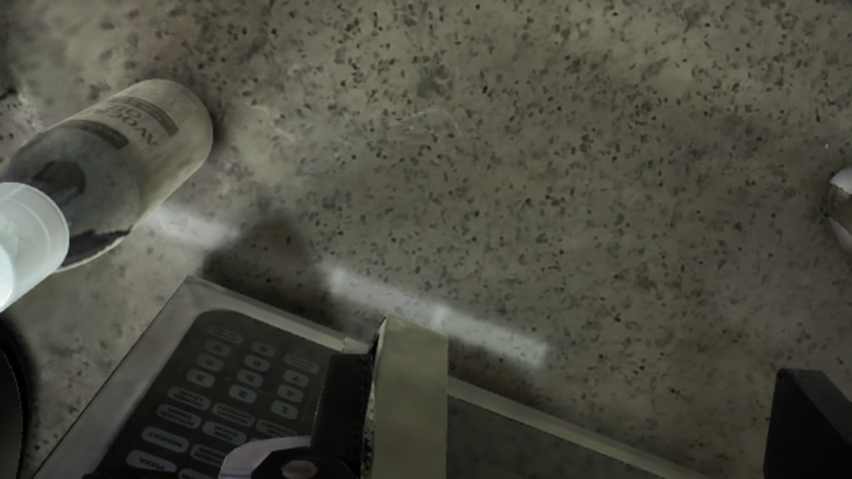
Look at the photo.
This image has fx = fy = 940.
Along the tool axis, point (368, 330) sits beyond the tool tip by 33 centimeters.
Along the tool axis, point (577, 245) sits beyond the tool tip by 32 centimeters.
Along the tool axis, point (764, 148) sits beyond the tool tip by 32 centimeters.
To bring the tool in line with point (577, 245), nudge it right.
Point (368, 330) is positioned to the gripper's left.
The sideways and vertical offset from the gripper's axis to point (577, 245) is 6 centimeters right and 7 centimeters down.
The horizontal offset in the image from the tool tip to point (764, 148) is 15 centimeters right.
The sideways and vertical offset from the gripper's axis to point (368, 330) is 6 centimeters left and 12 centimeters down.
